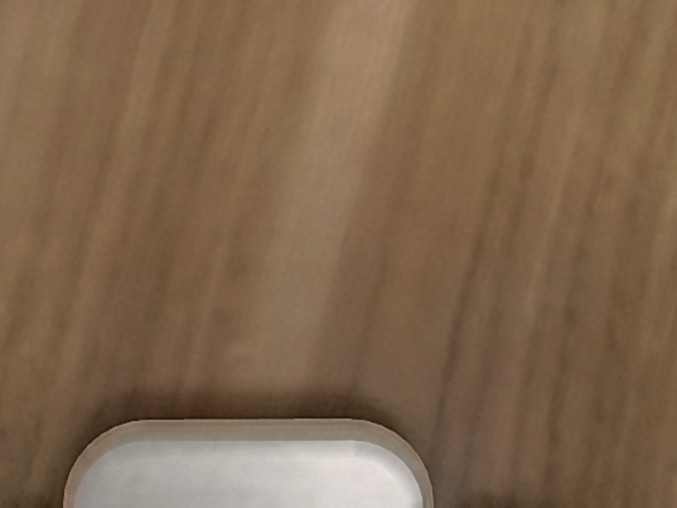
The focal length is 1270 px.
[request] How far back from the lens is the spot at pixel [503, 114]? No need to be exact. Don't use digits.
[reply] Twenty-three centimetres.
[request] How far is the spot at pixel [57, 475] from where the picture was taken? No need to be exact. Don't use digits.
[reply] Twenty-two centimetres.
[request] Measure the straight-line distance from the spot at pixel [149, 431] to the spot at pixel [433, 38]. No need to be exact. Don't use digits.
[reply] Nine centimetres.
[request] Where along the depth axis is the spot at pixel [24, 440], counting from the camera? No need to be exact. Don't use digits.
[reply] Twenty-two centimetres.
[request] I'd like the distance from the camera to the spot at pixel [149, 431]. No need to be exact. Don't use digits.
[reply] Twenty centimetres.
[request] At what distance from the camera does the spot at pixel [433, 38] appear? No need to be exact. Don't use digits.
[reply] Twenty-three centimetres.
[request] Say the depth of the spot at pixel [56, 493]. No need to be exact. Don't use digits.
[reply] Twenty-two centimetres.
